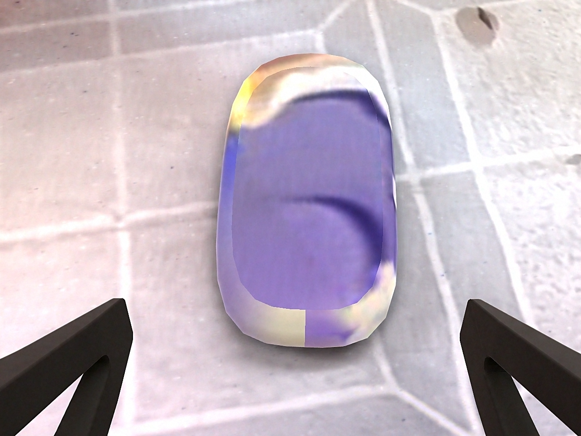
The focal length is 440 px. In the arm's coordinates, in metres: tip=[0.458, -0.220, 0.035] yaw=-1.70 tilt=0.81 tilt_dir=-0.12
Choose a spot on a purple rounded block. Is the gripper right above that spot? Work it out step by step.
Purple rounded block: pixel (319, 213)
Going straight down, the gripper lands at: (296, 326)
Offset right in the image ≈ 0.009 m
Offset up in the image ≈ 0.042 m
Image right, in the arm's axes = (cos(yaw), sin(yaw)) = (cos(-1.70), sin(-1.70)) = (-0.129, -0.992)
Image up, in the arm's axes = (-sin(yaw), cos(yaw)) = (0.992, -0.129)
Move = offset right · image right + offset up · image up = 0.009 · (-0.129, -0.992) + 0.042 · (0.992, -0.129) = (0.041, -0.014) m
New position = tip + move = (0.458, -0.220) + (0.041, -0.014) = (0.499, -0.234) m
Length of the move = √(0.041² + (-0.014)²) = 0.043 m
Lined up (within 0.02 m)? 0.043 ≥ 0.02, so no
